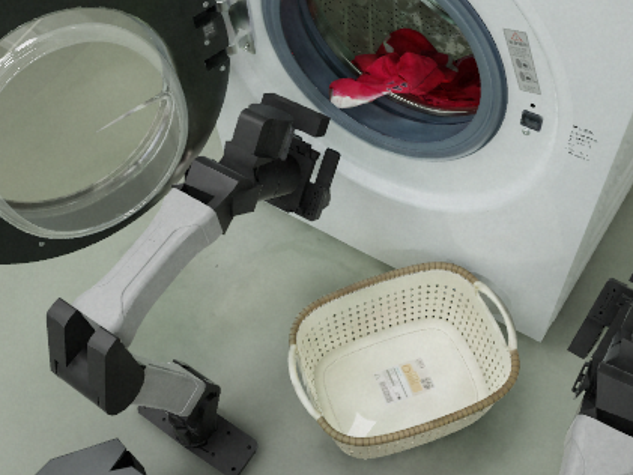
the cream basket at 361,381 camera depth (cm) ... 121.2
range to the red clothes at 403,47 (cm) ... 123.9
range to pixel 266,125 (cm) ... 89.7
